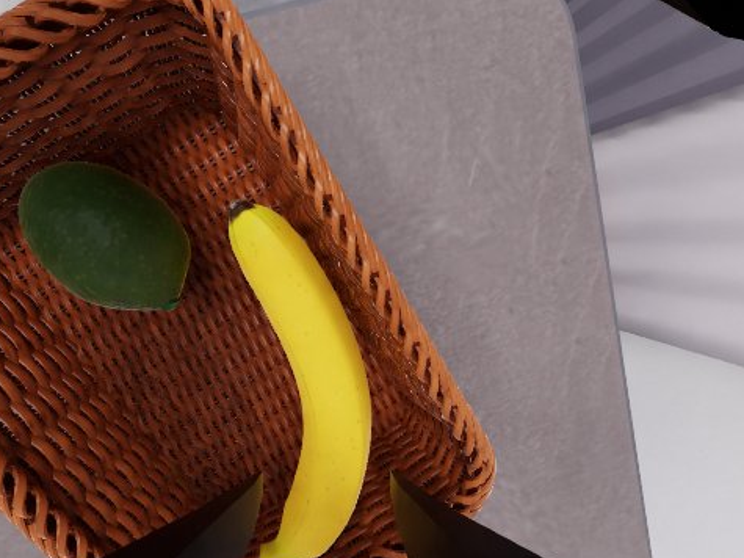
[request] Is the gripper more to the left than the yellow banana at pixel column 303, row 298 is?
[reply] no
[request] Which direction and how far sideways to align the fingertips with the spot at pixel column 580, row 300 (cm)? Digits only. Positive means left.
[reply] -18.7
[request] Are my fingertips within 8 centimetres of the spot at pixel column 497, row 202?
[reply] no
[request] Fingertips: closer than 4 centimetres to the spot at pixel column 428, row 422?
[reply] no
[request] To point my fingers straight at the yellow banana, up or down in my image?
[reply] up
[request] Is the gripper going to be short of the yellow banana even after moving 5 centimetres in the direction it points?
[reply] no
